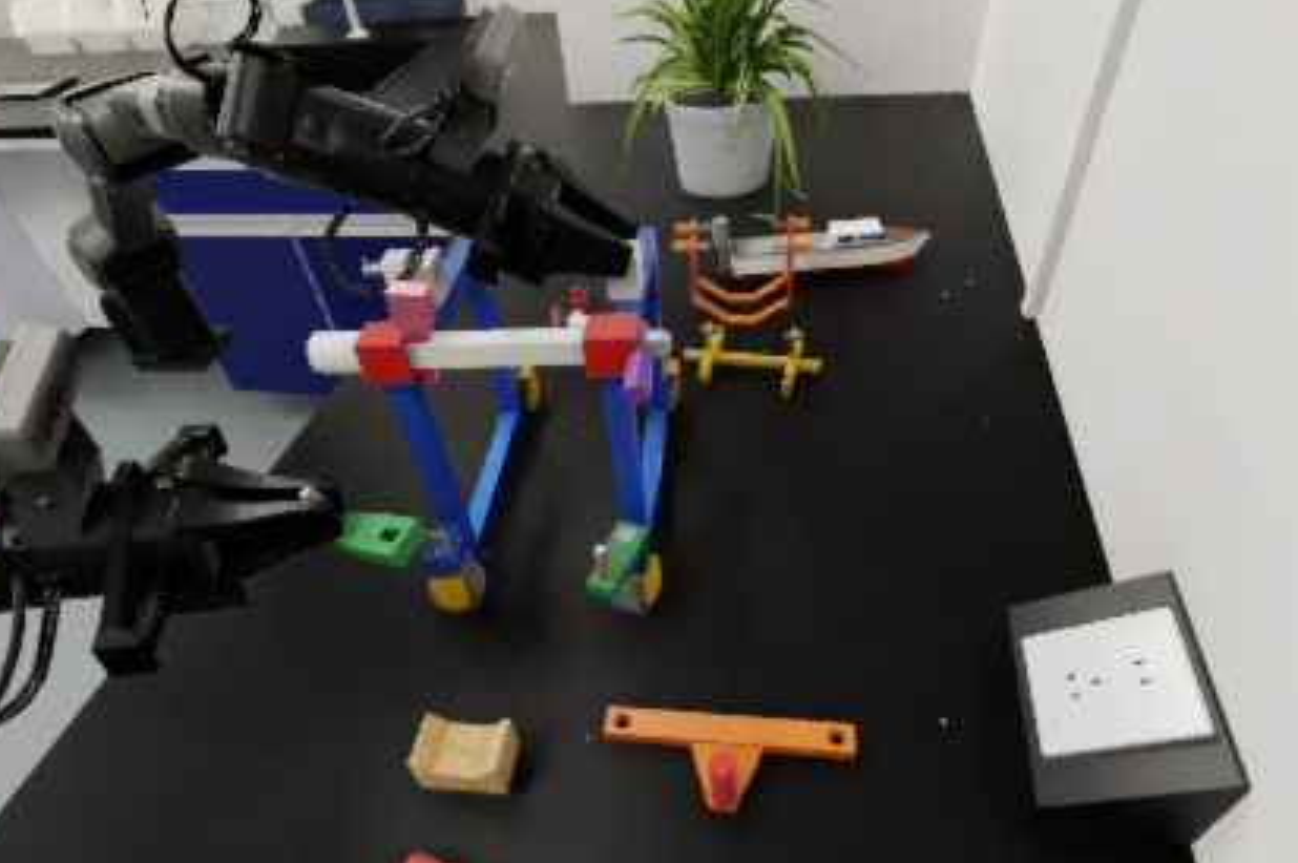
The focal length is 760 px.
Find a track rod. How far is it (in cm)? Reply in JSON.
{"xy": [726, 760], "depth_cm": 44.0}
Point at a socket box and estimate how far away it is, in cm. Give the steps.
Location: (1104, 688)
Endpoints: (1089, 589), (1148, 840)
Apparent span = √((1148 - 1089)² + (840 - 589)²) = 258 px
Physical span ≈ 15.4 cm
Distance from the camera = focal length × physical span / apparent span = 760 × 15.4 / 258 = 45.4 cm
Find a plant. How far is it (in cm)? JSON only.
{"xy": [735, 143], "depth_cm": 102.7}
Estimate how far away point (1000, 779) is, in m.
0.47
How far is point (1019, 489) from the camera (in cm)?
64.1
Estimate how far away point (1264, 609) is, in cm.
38.7
